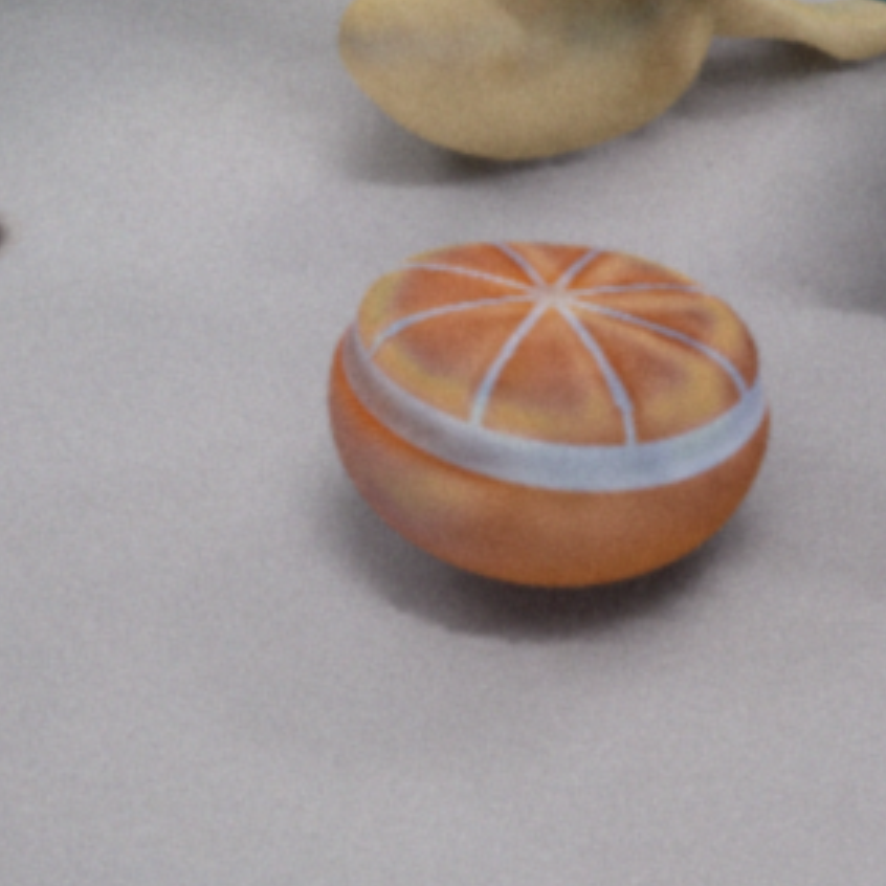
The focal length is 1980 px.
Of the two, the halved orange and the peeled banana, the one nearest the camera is the halved orange.
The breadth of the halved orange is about 5.9 cm.
